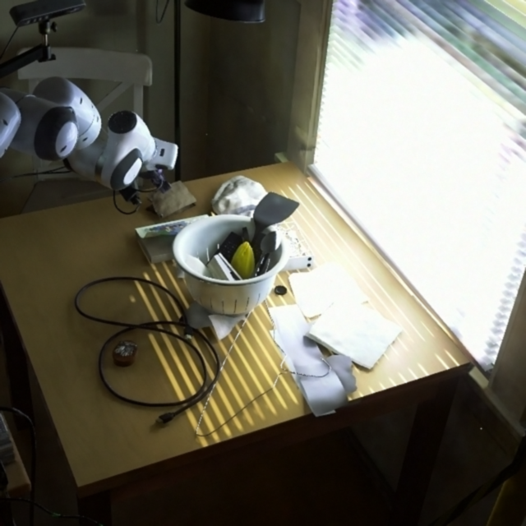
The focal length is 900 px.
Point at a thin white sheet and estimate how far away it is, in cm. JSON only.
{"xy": [324, 292], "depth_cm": 217.3}
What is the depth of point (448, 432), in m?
2.258
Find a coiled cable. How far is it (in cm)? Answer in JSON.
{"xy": [164, 417], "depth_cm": 182.5}
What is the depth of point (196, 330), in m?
2.041
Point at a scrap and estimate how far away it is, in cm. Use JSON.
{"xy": [199, 316], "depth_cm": 207.7}
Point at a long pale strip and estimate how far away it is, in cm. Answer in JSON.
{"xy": [308, 360], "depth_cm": 199.1}
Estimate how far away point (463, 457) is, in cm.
221.7
